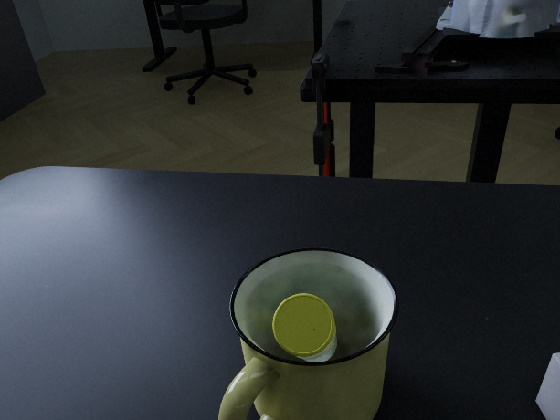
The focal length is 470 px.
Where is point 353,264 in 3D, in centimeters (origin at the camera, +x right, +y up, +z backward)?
(4.7, -3.5, -30.0)

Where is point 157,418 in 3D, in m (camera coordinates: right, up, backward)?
(-0.081, -0.138, -0.309)

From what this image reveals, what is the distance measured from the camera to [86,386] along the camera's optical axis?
33.4 centimetres

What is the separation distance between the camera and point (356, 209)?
19.77 inches

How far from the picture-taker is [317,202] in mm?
520

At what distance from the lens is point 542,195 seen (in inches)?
19.63

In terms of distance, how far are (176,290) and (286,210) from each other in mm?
155

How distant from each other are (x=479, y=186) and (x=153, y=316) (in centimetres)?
36.9

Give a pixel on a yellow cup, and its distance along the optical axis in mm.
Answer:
[359, 297], 305 mm

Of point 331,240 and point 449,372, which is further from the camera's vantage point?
point 331,240

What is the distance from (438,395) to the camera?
0.308m

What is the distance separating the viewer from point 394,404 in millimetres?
306

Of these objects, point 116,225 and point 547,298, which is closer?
point 547,298

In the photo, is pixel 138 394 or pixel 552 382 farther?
pixel 138 394

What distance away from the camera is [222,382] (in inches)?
12.97

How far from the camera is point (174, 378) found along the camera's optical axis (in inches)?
13.18

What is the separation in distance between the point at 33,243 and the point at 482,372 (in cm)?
43.9

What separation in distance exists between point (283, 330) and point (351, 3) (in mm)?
1077
